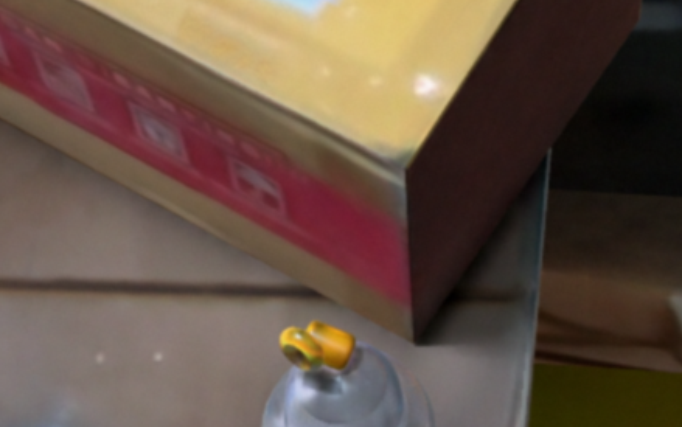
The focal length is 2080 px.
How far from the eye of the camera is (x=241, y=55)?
19.95 inches

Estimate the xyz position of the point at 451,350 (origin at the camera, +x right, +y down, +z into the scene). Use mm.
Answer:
(31, 38, 583)

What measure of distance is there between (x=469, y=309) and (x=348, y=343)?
9.8 centimetres

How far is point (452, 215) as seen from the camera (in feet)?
1.814

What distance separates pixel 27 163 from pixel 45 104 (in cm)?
3.2

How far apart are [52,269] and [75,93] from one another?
58mm

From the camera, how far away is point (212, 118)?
0.534 meters

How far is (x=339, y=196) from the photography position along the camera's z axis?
1.731 ft

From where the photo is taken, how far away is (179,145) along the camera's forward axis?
0.562 meters

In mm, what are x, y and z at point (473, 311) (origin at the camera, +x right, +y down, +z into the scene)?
(37, 28, 588)

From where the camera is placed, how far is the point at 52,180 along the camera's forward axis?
619 millimetres

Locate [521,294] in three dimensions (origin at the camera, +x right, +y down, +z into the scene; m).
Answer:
(0.051, 0.023, 0.590)

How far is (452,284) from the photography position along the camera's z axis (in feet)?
1.934

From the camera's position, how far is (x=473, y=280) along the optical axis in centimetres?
59.3

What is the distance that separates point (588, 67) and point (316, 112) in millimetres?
133

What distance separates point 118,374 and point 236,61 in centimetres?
12.1

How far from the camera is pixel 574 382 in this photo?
134.8cm

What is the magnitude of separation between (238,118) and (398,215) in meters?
0.047
